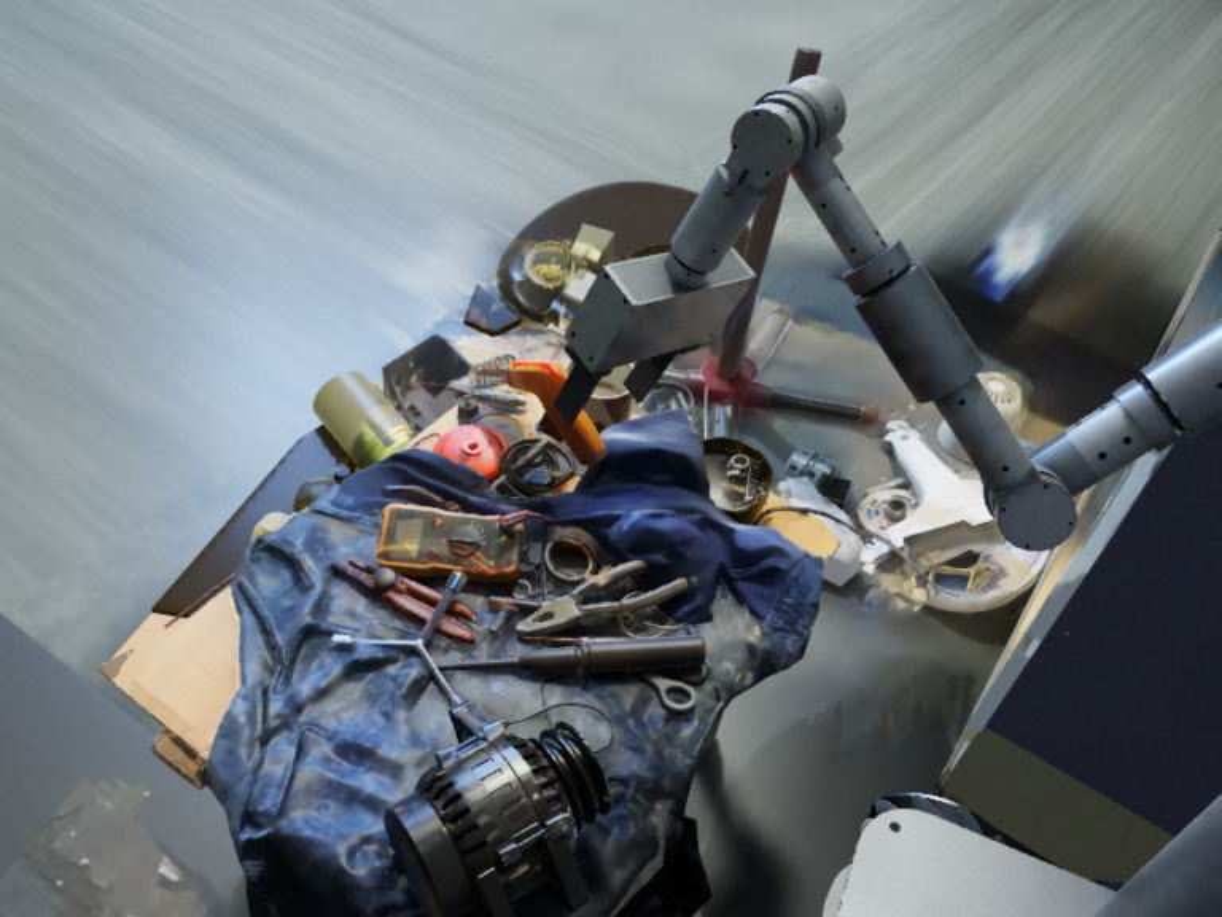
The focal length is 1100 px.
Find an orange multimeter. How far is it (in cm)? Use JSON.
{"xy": [495, 551], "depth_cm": 119.3}
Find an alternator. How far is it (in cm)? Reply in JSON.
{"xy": [486, 831], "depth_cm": 88.9}
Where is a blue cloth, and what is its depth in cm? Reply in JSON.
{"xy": [656, 502], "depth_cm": 123.8}
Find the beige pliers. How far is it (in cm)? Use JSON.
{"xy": [565, 608], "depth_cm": 116.5}
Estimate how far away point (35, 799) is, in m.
1.450
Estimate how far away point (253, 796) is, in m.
1.003
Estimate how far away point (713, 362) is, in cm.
208.1
